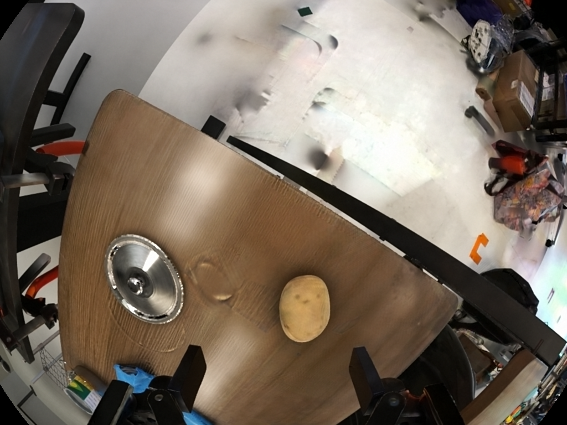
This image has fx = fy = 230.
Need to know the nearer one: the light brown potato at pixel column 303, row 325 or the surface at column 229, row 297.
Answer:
the light brown potato at pixel column 303, row 325
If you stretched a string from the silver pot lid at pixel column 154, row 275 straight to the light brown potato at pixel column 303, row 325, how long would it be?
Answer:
approx. 0.140 m
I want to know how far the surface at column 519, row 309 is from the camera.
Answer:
approx. 0.127 m
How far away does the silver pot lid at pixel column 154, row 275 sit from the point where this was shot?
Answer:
approx. 0.184 m
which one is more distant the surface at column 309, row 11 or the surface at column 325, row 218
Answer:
the surface at column 309, row 11
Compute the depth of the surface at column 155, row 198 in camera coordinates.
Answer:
approx. 0.176 m
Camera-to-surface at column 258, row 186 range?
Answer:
approx. 0.174 m
